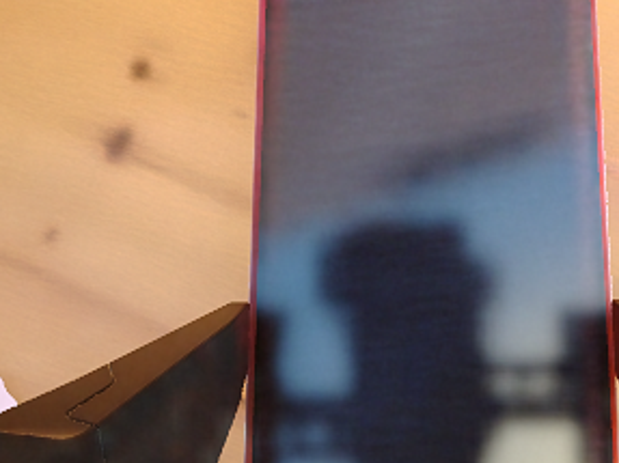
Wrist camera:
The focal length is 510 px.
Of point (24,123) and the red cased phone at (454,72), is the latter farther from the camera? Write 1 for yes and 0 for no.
0
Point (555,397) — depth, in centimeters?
10 cm
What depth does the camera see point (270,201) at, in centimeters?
11 cm
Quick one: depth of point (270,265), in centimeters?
11 cm
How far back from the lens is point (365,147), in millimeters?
109 mm
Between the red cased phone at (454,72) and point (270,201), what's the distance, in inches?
2 in
